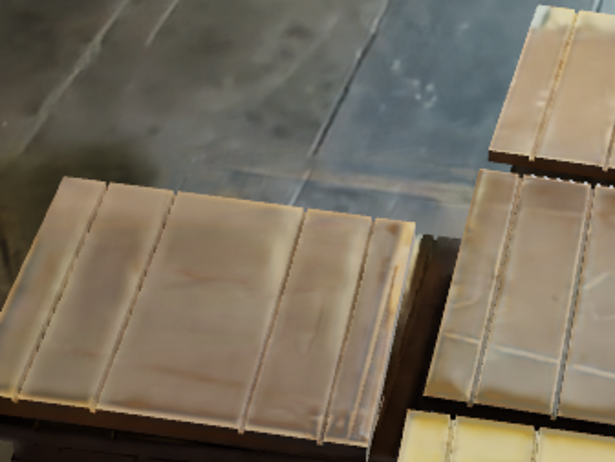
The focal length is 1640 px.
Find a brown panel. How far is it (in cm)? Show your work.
Pixel: (222, 325)
Edges: (11, 291), (391, 343)
Span in pixels = sqrt((391 - 11)**2 + (343 - 291)**2) = 384 px
True span ~ 13.7 cm
Distance = focal length * true span / span in pixels = 1640 * 13.7 / 384 = 58.5 cm
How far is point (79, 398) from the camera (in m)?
0.55
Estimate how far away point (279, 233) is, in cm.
61.5
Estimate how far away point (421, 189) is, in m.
1.22
